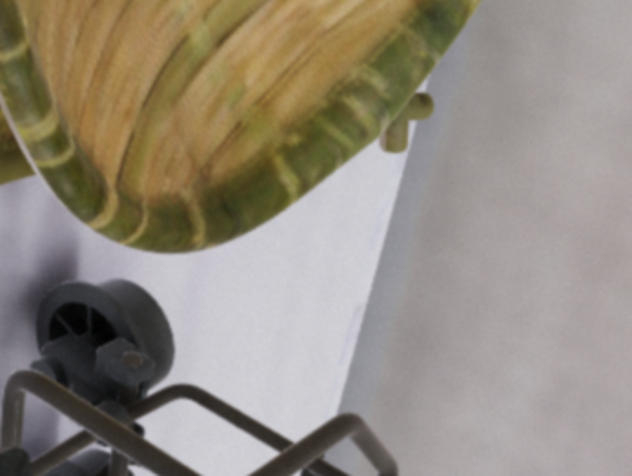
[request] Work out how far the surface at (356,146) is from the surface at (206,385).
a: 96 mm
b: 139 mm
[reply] b
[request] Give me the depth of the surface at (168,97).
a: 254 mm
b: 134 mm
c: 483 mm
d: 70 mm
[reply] a
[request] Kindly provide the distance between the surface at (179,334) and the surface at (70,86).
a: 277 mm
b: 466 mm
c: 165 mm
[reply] c
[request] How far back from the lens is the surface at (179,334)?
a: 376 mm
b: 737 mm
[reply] a
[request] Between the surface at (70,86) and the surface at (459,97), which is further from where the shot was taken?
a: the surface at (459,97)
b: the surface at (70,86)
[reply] a
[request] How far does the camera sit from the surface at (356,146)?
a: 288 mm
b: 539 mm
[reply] a
